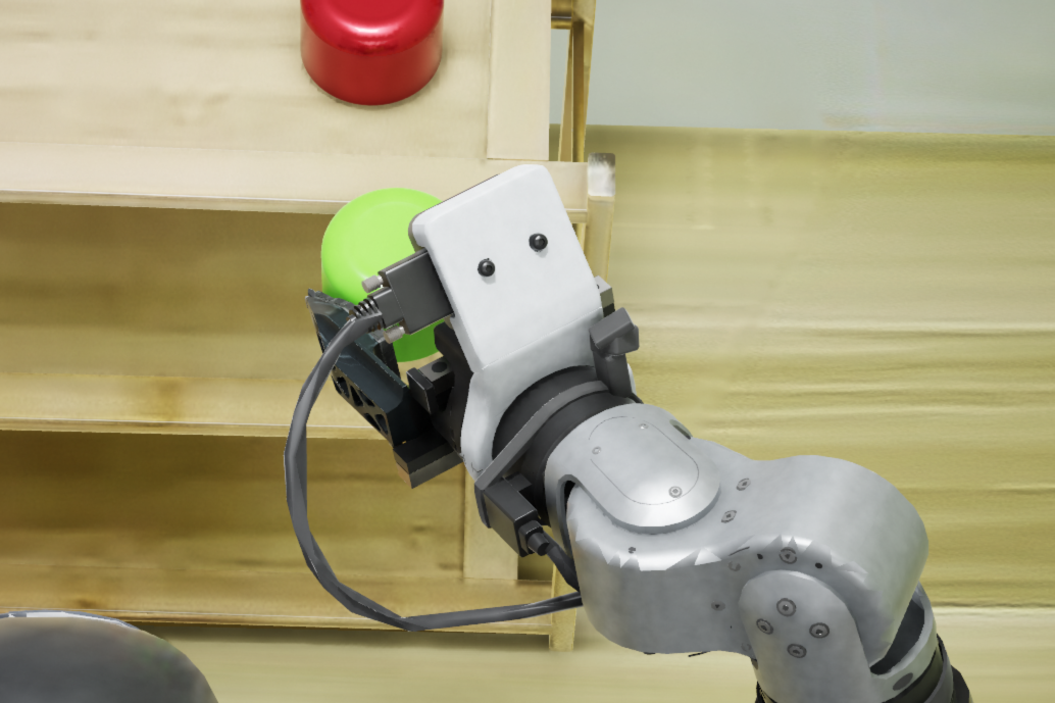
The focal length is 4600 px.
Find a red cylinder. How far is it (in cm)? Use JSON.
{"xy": [334, 73], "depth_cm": 165.1}
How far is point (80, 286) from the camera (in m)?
1.79
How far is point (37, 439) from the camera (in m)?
1.91
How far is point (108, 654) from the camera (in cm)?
125.0
